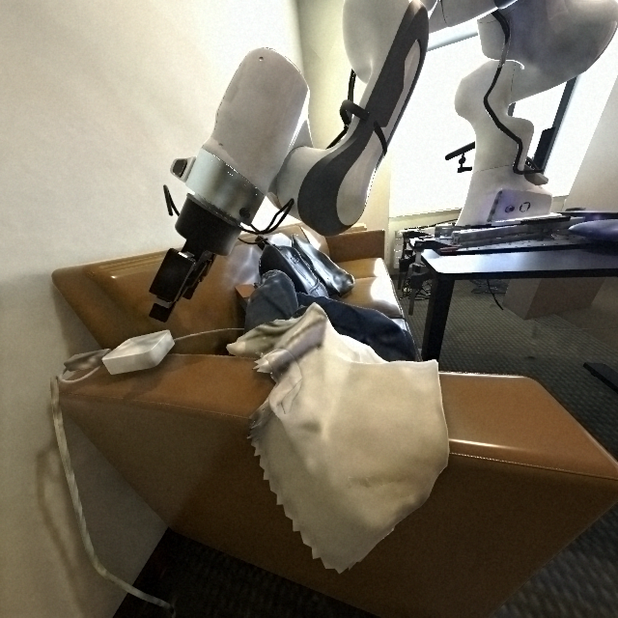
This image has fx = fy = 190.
<question>Quick check: how far is the cream white cloth at 325,419 from the white power adapter at 125,356? (in meters) Answer in JSON.</question>
<answer>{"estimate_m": 0.321}</answer>
<question>Quick check: how far is the dark gray bag at 320,259 from the point at 195,358? (in meters) Answer in JSON.</question>
<answer>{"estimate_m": 1.021}</answer>
<question>Quick check: how far is the point at 335,505 from the point at 190,391? (in meters) Answer in JSON.</question>
<answer>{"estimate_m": 0.210}</answer>
<question>Quick check: how far is the point at 36,202 from the point at 470,363? (in meters) Answer in JSON.</question>
<answer>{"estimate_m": 1.683}</answer>
